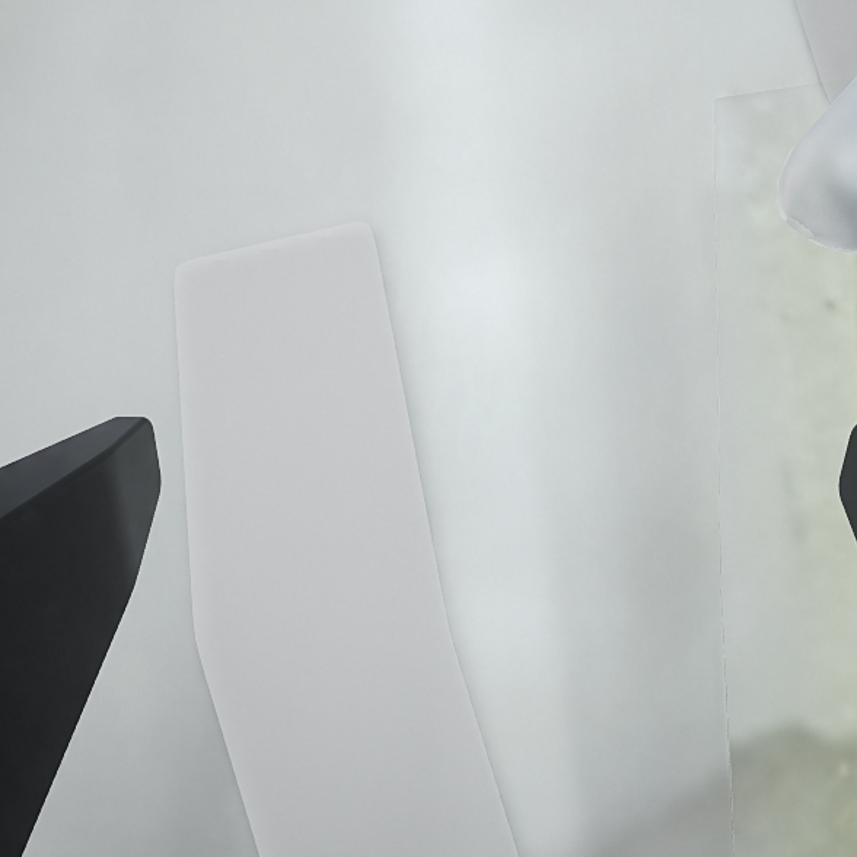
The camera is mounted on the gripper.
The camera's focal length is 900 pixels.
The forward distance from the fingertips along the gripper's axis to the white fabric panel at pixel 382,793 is 7.9 cm.
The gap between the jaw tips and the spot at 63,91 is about 25.2 cm.
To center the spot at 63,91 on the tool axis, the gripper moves 13.1 cm to the left and 1.8 cm up.
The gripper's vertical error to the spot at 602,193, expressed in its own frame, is 1.1 cm down.
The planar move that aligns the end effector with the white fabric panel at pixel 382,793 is 2.3 cm to the left and 15.3 cm down.
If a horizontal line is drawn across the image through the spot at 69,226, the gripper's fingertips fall below it.
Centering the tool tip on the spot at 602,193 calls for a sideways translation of 4.5 cm to the right.
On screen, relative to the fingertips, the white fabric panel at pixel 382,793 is lower.
